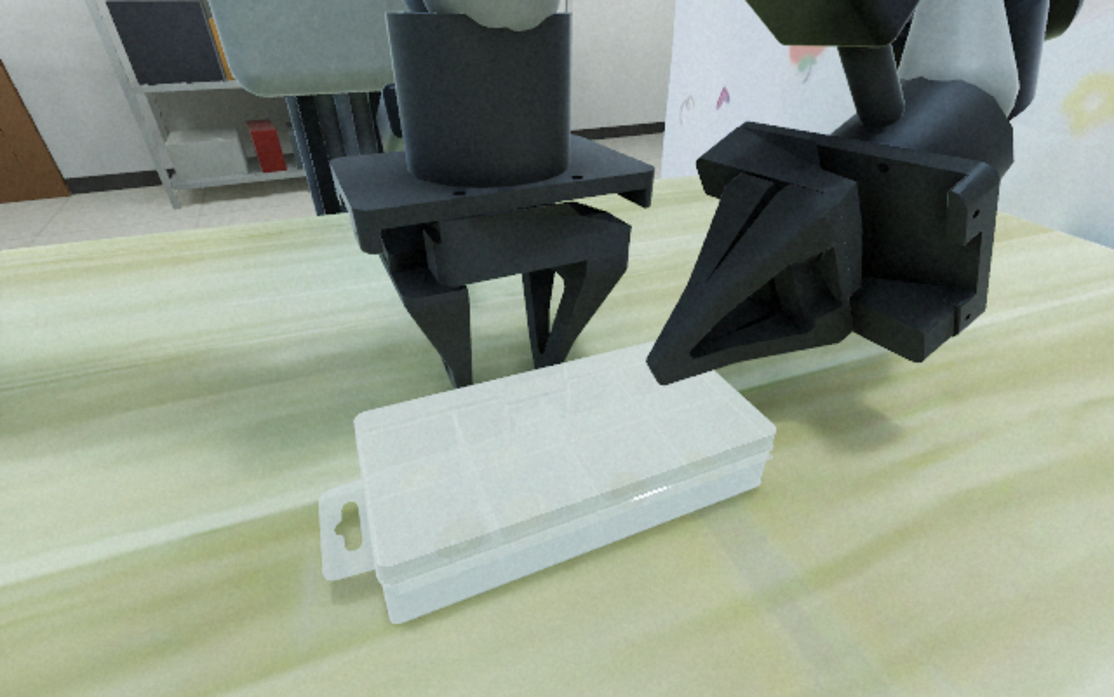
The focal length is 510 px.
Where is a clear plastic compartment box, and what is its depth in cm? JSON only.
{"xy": [491, 446], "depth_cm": 17.1}
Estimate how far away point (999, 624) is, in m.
0.153
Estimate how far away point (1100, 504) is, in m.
0.190
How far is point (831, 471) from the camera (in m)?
0.201
